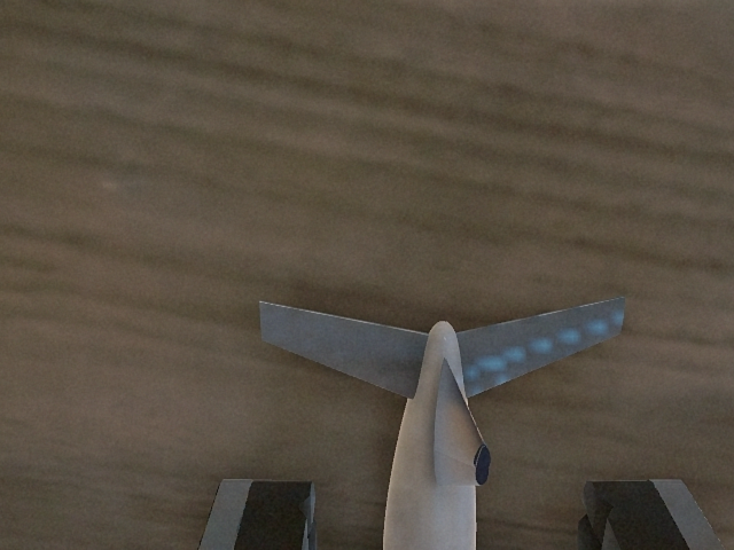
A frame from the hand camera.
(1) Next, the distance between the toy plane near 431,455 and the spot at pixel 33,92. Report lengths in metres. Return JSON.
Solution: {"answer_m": 0.079}
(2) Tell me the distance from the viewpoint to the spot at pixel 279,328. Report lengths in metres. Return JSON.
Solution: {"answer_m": 0.092}
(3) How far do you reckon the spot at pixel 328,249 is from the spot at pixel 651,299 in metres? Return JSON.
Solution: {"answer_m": 0.057}
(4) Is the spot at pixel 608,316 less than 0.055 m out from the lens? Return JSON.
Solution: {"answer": false}
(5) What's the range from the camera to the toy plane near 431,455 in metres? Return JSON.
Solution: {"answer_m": 0.098}
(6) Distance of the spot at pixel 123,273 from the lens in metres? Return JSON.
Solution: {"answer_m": 0.113}
